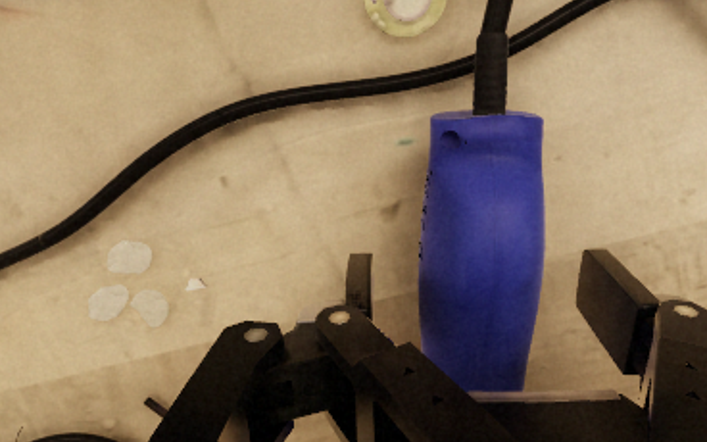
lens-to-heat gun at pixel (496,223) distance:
0.125 metres
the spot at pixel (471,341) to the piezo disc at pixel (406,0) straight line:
0.111 metres
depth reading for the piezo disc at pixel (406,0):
0.166 metres
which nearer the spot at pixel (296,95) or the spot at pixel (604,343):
the spot at pixel (604,343)
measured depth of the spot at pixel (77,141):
0.188 metres
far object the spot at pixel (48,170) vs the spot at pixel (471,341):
the spot at pixel (48,170)
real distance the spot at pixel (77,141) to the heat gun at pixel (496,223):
0.152 metres
